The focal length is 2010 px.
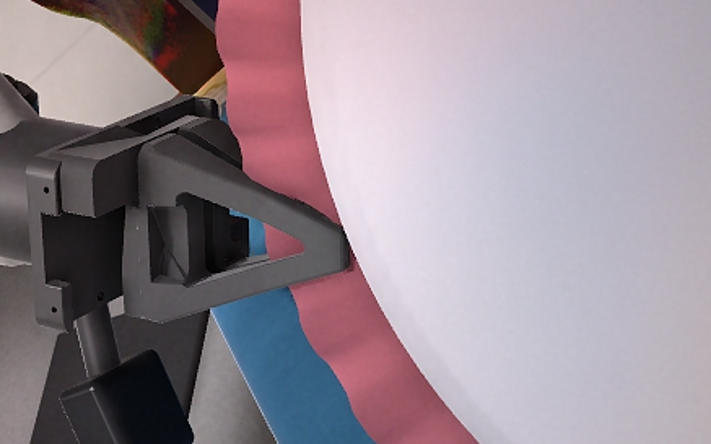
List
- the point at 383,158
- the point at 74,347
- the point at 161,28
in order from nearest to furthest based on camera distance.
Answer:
the point at 383,158 → the point at 161,28 → the point at 74,347

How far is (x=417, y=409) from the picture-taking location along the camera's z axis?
709mm

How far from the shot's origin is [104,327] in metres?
0.774

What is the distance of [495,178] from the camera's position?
0.639 meters

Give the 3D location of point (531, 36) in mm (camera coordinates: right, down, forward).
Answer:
(54, -57, 617)

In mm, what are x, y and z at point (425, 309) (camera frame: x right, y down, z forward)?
(23, 29, 670)

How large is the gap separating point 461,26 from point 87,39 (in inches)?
60.46

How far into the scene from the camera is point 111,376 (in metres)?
0.768

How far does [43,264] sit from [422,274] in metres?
0.141

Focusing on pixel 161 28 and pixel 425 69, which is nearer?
pixel 425 69

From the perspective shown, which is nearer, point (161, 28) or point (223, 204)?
point (223, 204)

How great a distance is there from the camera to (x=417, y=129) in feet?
2.132

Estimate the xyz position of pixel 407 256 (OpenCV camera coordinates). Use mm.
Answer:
(17, 11, 667)

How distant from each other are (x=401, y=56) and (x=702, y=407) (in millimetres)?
145

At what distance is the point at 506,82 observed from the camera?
0.626 meters

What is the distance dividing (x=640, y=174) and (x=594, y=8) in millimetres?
52

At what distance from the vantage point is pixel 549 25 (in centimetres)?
61.2

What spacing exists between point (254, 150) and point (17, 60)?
152.1cm

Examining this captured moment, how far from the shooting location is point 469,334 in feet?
2.174

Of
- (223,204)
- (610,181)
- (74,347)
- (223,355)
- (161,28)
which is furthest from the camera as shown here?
(74,347)

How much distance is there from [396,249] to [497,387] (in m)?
0.056

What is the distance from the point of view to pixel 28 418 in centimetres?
146.9

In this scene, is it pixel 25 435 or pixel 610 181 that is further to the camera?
pixel 25 435
